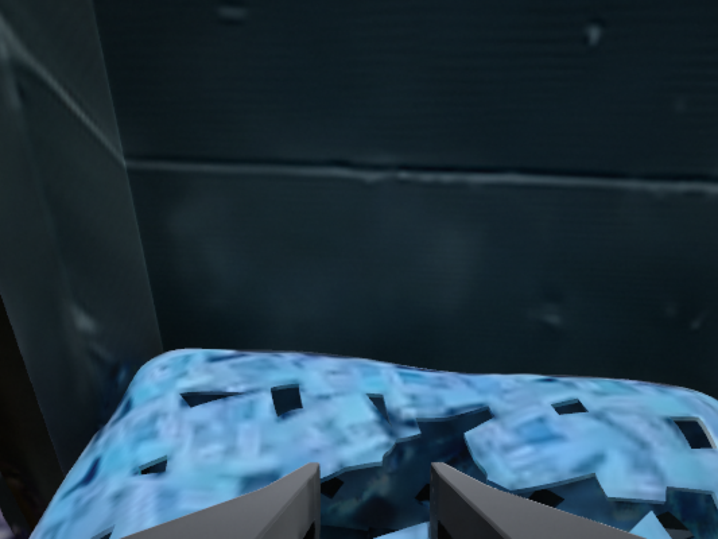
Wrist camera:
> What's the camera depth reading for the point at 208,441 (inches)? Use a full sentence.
The camera is separated from the point at 208,441 by 7.3 in.
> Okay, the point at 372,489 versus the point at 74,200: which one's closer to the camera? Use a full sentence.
Between the point at 74,200 and the point at 372,489, the nearer to the camera turns out to be the point at 74,200.
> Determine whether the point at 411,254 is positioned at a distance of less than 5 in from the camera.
No
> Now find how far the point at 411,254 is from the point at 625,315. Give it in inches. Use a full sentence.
The segment joining the point at 625,315 and the point at 411,254 has a length of 3.2 in.
